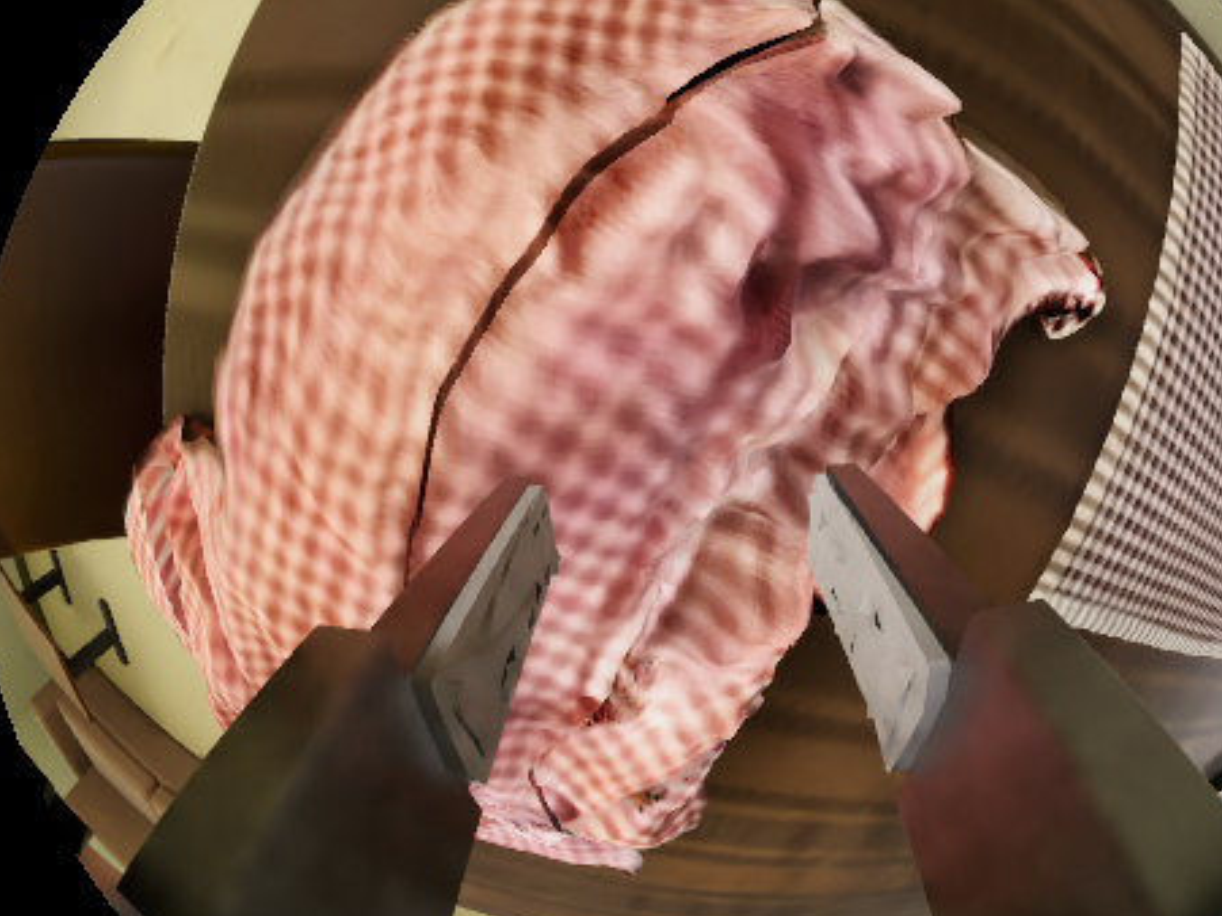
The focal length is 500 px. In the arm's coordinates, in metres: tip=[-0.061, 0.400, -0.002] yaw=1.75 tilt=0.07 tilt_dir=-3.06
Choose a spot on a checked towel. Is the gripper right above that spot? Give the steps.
Checked towel: at (1215, 556)
Where the gripper would land: (680, 450)
Error right in the image ≈ 0.300 m
Error up in the image ≈ -0.080 m
Image right, in the arm's axes = (cos(yaw), sin(yaw)) = (cos(1.75), sin(1.75)) = (-0.178, 0.984)
Image up, in the arm's axes = (-sin(yaw), cos(yaw)) = (-0.984, -0.178)
Move = error right × image right + error up × image up = 0.300 × (-0.178, 0.984) + (-0.080) × (-0.984, -0.178) = (0.025, 0.309) m
New position = tip + move = (-0.061, 0.400) + (0.025, 0.309) = (-0.036, 0.709) m
Distance to move = √(0.025² + 0.309²) = 0.310 m
Lined up (within 0.02 m)? 0.310 ≥ 0.02, so no
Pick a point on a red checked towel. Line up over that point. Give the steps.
Red checked towel: at (266, 502)
Where the gripper would land: (680, 450)
Error right in the image ≈ -0.105 m
Error up in the image ≈ -0.003 m
Image right, in the arm's axes = (cos(yaw), sin(yaw)) = (cos(1.75), sin(1.75)) = (-0.178, 0.984)
Image up, in the arm's axes = (-sin(yaw), cos(yaw)) = (-0.984, -0.178)
Move = error right × image right + error up × image up = -0.105 × (-0.178, 0.984) + (-0.003) × (-0.984, -0.178) = (0.022, -0.103) m
New position = tip + move = (-0.061, 0.400) + (0.022, -0.103) = (-0.039, 0.297) m
Distance to move = √(0.022² + (-0.103)²) = 0.105 m
Lined up before moving (within 0.02 m)? 0.105 ≥ 0.02, so no
